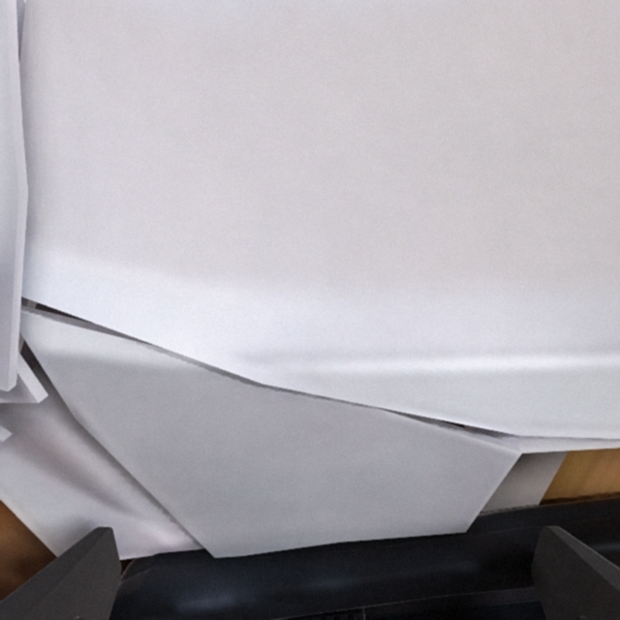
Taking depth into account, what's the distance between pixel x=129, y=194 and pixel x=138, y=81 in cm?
1.6
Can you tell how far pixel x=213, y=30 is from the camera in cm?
6.1
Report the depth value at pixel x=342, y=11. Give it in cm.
6.2
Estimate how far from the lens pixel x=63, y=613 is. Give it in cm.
7.1
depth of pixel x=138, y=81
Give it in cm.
6.2
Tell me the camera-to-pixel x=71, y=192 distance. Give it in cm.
6.5
